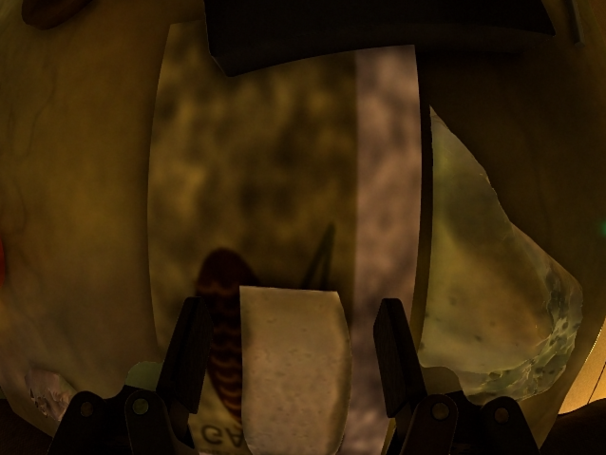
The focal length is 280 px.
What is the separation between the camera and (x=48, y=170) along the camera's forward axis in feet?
0.35

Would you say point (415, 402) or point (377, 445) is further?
point (377, 445)

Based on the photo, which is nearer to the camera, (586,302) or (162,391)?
(162,391)

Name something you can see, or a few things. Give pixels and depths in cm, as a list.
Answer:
- curved paper [280,324]: 10.4 cm

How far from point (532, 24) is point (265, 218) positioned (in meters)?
0.14

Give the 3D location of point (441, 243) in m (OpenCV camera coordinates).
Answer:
(0.058, 0.007, 0.109)

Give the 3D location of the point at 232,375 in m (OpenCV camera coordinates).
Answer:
(-0.032, 0.066, 0.112)

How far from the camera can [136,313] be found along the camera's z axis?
118 mm

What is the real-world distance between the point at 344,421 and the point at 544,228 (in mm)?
144

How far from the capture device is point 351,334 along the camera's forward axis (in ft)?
0.36

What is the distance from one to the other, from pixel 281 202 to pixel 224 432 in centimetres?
12.3

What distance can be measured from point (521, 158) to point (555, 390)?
0.19 m

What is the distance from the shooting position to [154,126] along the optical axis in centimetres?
9.6

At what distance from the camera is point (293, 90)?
9.5 centimetres

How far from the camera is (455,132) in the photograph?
106mm

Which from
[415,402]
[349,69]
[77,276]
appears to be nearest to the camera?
[415,402]

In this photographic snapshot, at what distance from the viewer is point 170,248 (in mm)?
103

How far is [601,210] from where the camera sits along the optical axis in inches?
4.36
